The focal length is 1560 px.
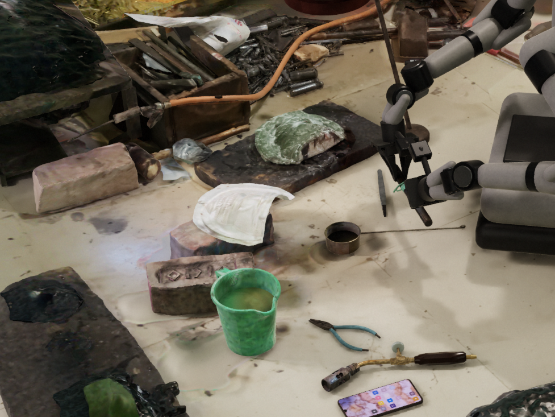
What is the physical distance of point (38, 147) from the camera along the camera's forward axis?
4076mm

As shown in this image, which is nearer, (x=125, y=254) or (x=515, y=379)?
(x=515, y=379)

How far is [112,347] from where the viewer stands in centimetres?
334.2

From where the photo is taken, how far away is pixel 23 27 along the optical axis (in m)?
4.04

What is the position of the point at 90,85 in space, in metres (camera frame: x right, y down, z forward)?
(-0.460, -0.304, 3.841)

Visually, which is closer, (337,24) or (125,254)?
(125,254)

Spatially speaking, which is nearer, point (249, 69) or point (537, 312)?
point (537, 312)

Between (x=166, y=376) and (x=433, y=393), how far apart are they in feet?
1.86

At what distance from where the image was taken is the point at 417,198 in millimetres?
3489

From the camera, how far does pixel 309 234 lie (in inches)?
145.81

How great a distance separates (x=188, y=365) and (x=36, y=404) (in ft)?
1.12

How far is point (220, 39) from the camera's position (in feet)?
14.55

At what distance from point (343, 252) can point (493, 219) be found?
362 millimetres

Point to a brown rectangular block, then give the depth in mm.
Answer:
[412, 25], 4377 mm

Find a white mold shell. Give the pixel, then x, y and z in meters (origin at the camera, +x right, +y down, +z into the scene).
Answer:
(245, 214), at (-0.073, 0.013, 3.578)

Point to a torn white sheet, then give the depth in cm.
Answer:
[213, 30], 427.1 cm

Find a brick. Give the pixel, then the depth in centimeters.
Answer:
[108,174], 384.6 centimeters

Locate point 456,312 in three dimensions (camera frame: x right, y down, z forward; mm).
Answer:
(394, 229, 3435)

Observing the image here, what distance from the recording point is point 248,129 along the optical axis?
160.71 inches

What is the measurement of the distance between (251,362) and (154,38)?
119.2cm

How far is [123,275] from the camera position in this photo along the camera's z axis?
11.879 feet
